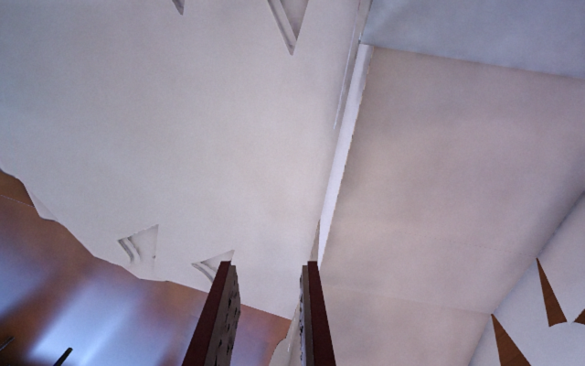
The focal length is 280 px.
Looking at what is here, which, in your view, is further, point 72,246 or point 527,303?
point 72,246

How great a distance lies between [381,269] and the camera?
230 millimetres

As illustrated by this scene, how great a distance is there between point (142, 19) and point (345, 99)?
0.130 m

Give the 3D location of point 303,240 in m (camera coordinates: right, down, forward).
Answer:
(0.009, 0.046, 0.228)

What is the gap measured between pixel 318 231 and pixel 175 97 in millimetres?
139

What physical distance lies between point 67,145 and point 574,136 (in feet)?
1.107

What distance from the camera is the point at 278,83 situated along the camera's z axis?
175mm

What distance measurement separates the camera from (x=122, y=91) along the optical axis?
18.9 centimetres

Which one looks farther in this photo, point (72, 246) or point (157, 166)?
point (72, 246)

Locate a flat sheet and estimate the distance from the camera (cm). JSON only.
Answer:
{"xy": [143, 270], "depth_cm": 27.3}

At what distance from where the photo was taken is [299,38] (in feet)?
0.534

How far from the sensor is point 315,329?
0.081m

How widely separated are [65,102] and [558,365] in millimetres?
376

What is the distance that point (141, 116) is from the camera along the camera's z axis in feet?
0.642

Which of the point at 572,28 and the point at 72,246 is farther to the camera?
the point at 72,246

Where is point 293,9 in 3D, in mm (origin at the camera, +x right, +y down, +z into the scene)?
(1, -98, 160)

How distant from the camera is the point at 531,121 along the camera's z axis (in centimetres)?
16.6

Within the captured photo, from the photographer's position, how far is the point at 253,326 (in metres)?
1.483
